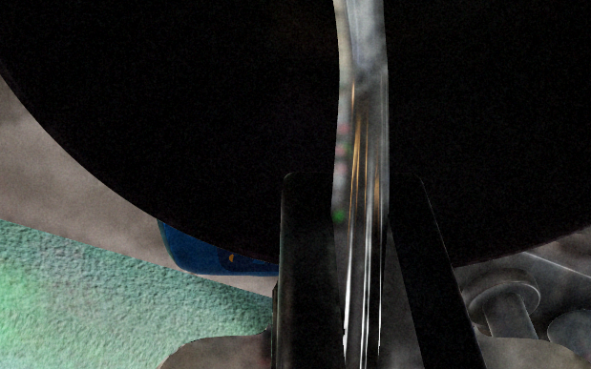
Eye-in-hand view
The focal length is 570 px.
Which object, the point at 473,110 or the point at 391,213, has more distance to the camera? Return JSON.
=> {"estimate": "point at 473,110"}
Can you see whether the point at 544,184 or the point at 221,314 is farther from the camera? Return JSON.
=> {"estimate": "point at 221,314"}
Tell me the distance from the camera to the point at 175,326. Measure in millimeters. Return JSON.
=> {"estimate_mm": 542}
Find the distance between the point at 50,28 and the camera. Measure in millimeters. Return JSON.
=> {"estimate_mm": 120}
